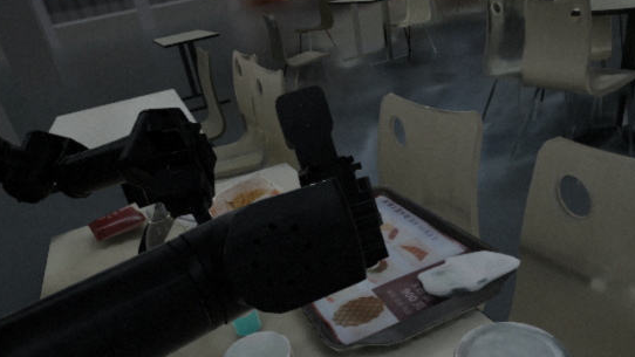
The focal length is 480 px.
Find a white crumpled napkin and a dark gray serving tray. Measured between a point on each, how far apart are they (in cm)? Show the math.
White crumpled napkin: pixel (452, 276), depth ~ 64.3 cm
Dark gray serving tray: pixel (491, 290), depth ~ 62.3 cm
Difference across the image ~ 4.8 cm
Depth difference = 64.3 - 62.3 = 2.0 cm
Straight-line distance = sqrt(difference across the image**2 + depth difference**2) = sqrt(4.8**2 + 2.0**2) = 5.2 cm
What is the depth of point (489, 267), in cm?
64.1
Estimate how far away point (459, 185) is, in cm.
102.4
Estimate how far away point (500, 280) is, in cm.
63.8
